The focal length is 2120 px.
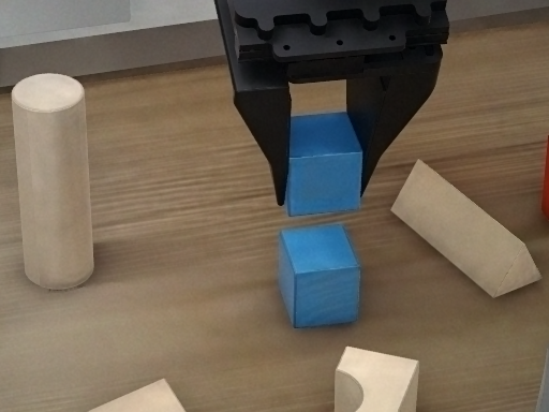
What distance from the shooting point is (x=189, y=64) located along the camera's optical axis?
1051 millimetres

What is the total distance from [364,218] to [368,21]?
6.90 inches

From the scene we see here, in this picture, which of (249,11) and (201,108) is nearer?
(249,11)

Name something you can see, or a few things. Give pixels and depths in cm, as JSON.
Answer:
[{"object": "plain wooden triangular prism", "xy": [480, 251], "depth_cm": 90.7}, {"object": "tall plain wooden cylinder", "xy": [62, 208], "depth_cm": 87.5}, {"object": "blue cube", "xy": [318, 158], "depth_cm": 83.8}]

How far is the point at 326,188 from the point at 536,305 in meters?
0.113

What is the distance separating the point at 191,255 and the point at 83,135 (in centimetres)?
8.6

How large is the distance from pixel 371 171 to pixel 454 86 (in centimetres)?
20.0

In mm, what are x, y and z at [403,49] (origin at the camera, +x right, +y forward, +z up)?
(49, 801, 59)

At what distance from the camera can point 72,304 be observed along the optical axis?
0.891 m

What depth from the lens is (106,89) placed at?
103.1 centimetres

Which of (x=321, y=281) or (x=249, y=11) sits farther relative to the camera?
(x=321, y=281)

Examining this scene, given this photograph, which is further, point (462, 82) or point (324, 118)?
point (462, 82)

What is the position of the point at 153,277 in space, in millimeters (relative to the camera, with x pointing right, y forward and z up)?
(-52, 907, -30)

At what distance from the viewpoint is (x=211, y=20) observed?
3.559ft

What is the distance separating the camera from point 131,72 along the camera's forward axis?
1045mm

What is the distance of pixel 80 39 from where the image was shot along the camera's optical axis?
3.505ft

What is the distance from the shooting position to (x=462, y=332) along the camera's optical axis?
2.885 feet

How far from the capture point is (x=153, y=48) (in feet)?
3.483
